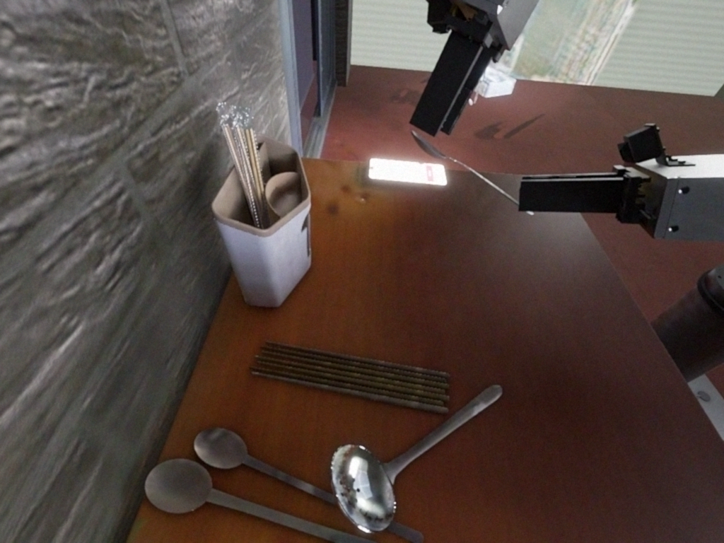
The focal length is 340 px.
Euclidean distance the silver metal spoon at pixel (430, 150) to the white cutlery holder at pixel (264, 273) ... 22.8cm
the long steel spoon at pixel (172, 483)–the silver perforated steel ladle at pixel (360, 461) distance ... 17.4cm
lens-to-silver perforated steel ladle at pixel (360, 461) distance ... 33.0cm
camera depth of the long steel spoon at pixel (172, 483) ... 31.2cm
farther target (the wrapped chopsticks at pixel (225, 127), the surface at (88, 518)) ... the wrapped chopsticks at pixel (225, 127)
